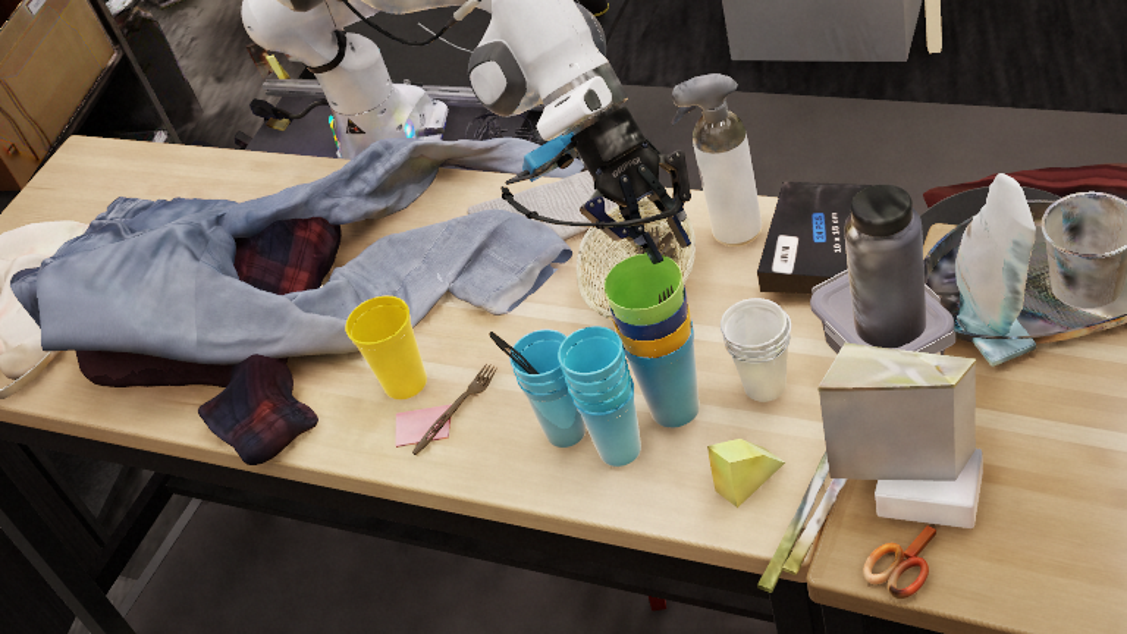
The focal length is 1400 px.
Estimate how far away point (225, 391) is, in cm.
191.0
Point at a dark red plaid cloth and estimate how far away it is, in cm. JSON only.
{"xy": [241, 421], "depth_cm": 188.6}
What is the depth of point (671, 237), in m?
1.956
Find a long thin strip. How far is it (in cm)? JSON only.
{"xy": [793, 568], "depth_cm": 156.2}
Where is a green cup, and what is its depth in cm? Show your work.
Position in the image: (633, 282)
Edges: (604, 289), (683, 289)
Apparent span = 683 - 604 = 79 px
Actual span ≈ 9.5 cm
Distance = focal length × actual span / apparent span = 1400 × 9.5 / 79 = 168.4 cm
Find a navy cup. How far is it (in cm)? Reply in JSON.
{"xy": [661, 330], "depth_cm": 160.5}
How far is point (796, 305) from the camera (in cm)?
184.8
